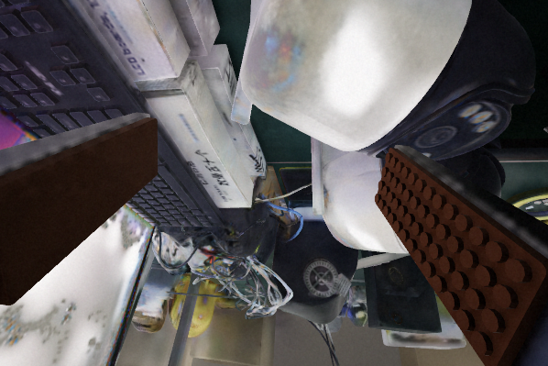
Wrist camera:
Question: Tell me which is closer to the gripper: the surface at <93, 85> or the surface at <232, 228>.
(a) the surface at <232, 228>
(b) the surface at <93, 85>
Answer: b

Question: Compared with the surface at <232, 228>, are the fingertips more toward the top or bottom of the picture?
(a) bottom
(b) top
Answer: b

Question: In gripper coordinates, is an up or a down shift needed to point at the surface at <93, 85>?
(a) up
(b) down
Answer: a

